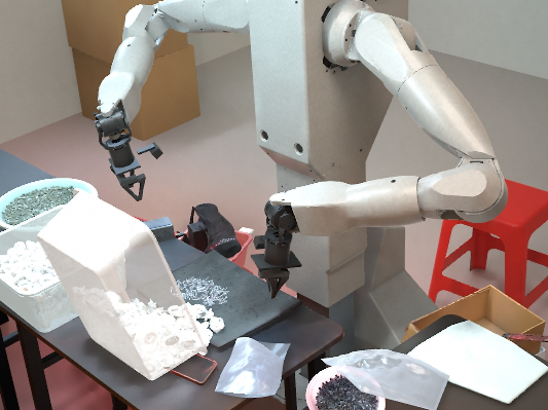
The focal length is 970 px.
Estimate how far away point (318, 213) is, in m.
2.091
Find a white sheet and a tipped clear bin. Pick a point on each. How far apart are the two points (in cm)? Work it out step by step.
White sheet: pixel (495, 358), depth ≈ 208.4 cm
Tipped clear bin: pixel (128, 309), depth ≈ 199.5 cm
Difference across the image ≈ 78.8 cm
Depth difference = 208.4 - 199.5 = 8.9 cm
Total distance = sqrt(difference across the image^2 + depth difference^2) = sqrt(78.8^2 + 8.9^2) = 79.3 cm
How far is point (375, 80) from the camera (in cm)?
242.9
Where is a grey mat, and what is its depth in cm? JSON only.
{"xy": [256, 308], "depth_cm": 231.9}
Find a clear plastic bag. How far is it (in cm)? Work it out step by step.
Pixel: (361, 365)
Edges: (327, 358), (443, 389)
Apparent size = sqrt((443 - 327)^2 + (389 - 358)^2) = 120 px
Physical size ≈ 26.2 cm
Distance from the camera = focal length * physical size / apparent size = 970 * 26.2 / 120 = 211.8 cm
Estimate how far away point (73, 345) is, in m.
2.264
